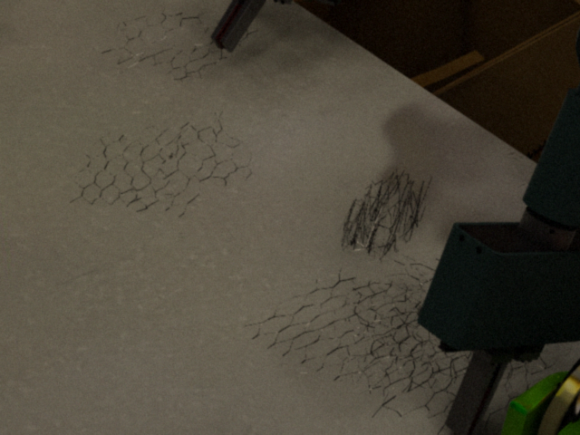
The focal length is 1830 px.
Which is more close to camera, the spot at pixel 381,310 or the spot at pixel 453,293? Tell me briefly.
The closer one is the spot at pixel 453,293.
Give me the depth of the spot at pixel 481,90. Round it. Tell me briefly.
It's roughly 2.4 m from the lens.
If you stretched a string from the spot at pixel 381,310 straight to the spot at pixel 9,120, how long would it be? Round it. Tell me briefly.
About 0.4 m apart.
Which is the far one, the spot at pixel 9,120 or the spot at pixel 165,354? Tell me briefly.
It would be the spot at pixel 9,120.
How far does the camera sit from the spot at pixel 390,415? Round it. Tell me briefly.
It's 1.3 m away.
Please tell me the depth of the spot at pixel 142,13 as seen from the camera. Round it. Tell me briefly.
I'd estimate 1.8 m.
